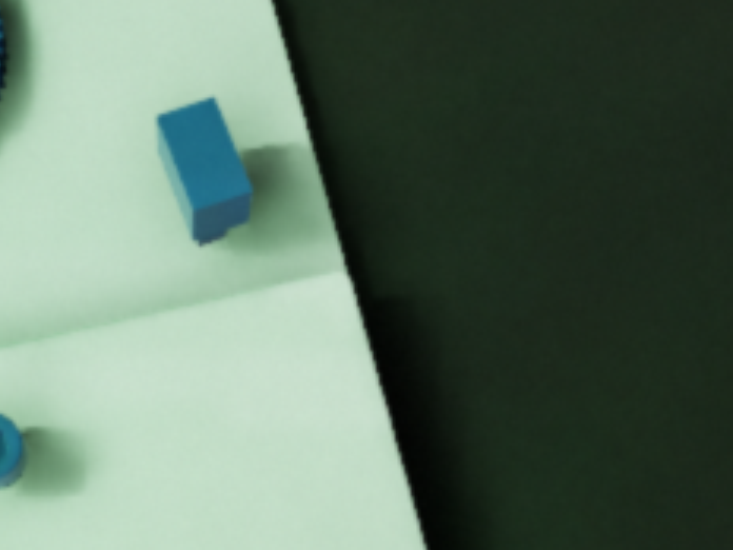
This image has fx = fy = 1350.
Between the blue block near (200, 188) and the spot at pixel (131, 197), what's the distance? (Unit: centimetres) Answer: 3.1 cm
Check: the blue block near (200, 188) nearer than 60 cm to camera? Answer: yes
i need the depth for the spot at pixel (58, 203)
(Unit: centimetres) Answer: 28.2 cm
The spot at pixel (526, 165) — depth? (Unit: centimetres) Answer: 30.5 cm
Where along the depth axis is the spot at pixel (620, 150), counting from the camera? (Unit: centimetres) Answer: 30.9 cm
